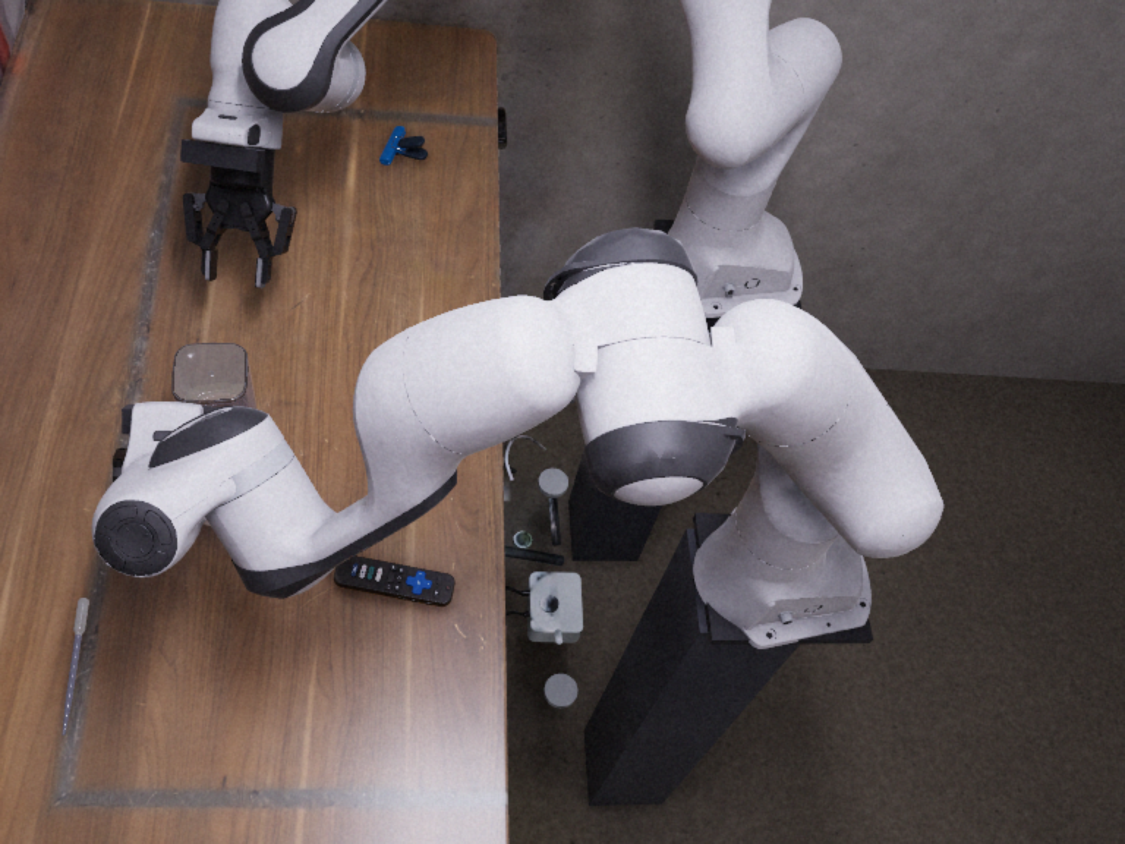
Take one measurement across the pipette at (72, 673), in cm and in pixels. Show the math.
Physical span ≈ 15.2 cm
Endpoints: (64, 735), (83, 598)
Span in the image = sqrt((83 - 64)^2 + (735 - 598)^2) = 138 px
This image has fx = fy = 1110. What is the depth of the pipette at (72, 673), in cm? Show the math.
Distance from the camera = focal length * physical span / span in the image = 1110 * 15.2 / 138 = 122.3 cm
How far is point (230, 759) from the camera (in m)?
1.187
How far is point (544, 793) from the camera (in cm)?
206.7
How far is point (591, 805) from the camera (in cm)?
206.0
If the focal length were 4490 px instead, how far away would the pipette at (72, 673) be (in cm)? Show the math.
Distance from the camera = focal length * physical span / span in the image = 4490 * 15.2 / 138 = 494.6 cm
